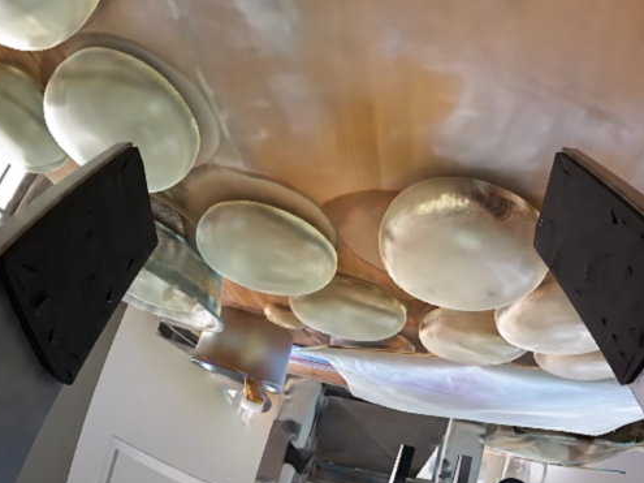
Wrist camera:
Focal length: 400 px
- Along the viewing direction, how far away is the flattened dough ball near 99,107? Use cm. Round it. Write numbers in words.
- Sixteen centimetres.
- For this image, determine the depth of the surface at 268,115. Use cm. Round it. Write numbers in words.
- Eighteen centimetres.
- how far the flattened dough ball near 99,107 from the surface at 262,195
Use cm. Round it. Write numbers in words.
- Eleven centimetres.
